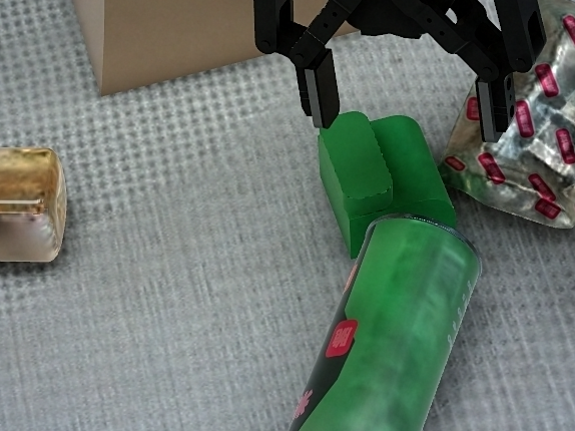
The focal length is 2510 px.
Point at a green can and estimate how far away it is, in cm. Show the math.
Position in the image: (404, 362)
Endpoints: (334, 314), (447, 357)
Size in pixels = √((447 − 334)² + (357 − 314)²) = 121 px
True size ≈ 6.4 cm
Distance = focal length × true size ÷ size in pixels = 2510 × 6.4 ÷ 121 = 132.8 cm
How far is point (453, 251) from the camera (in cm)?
134.7
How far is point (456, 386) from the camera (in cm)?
136.4
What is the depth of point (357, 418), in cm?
127.9
